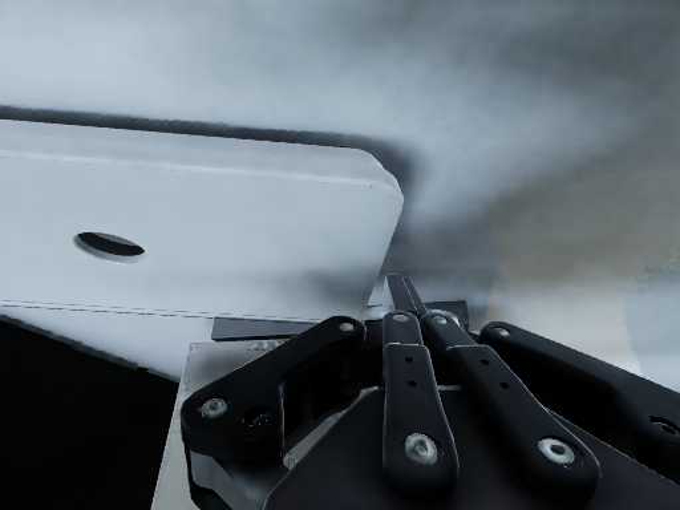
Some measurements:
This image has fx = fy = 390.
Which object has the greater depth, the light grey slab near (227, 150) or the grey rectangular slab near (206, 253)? The grey rectangular slab
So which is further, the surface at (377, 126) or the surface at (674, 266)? The surface at (674, 266)
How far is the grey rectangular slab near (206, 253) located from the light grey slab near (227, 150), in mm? Approx. 39 mm
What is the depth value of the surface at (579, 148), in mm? Approx. 110 mm
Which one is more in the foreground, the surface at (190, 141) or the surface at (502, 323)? The surface at (190, 141)
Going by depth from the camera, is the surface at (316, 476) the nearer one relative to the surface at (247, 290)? Yes
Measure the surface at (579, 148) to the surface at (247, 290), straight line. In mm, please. Approx. 116 mm
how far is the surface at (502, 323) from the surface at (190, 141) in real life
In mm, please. Approx. 106 mm
